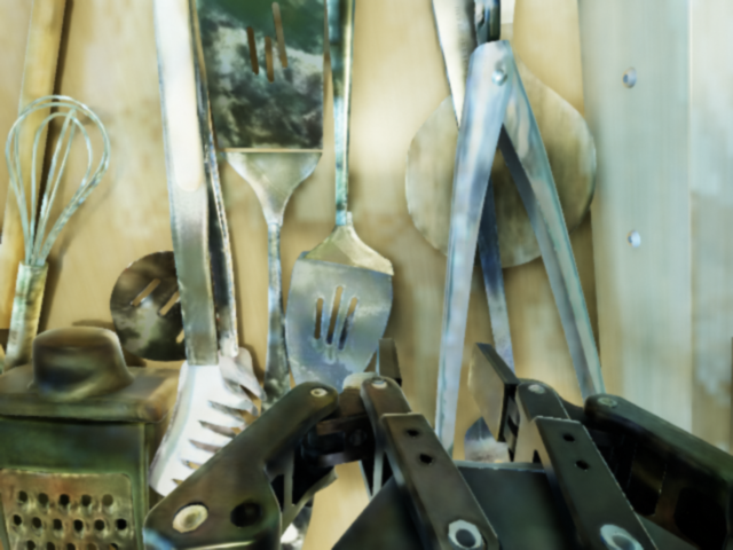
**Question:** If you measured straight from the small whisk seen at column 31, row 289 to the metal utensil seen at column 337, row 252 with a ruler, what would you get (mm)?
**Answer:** 168 mm

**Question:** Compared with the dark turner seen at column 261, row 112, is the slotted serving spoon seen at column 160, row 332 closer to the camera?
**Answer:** no

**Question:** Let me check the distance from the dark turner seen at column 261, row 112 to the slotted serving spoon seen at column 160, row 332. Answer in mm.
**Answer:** 143 mm

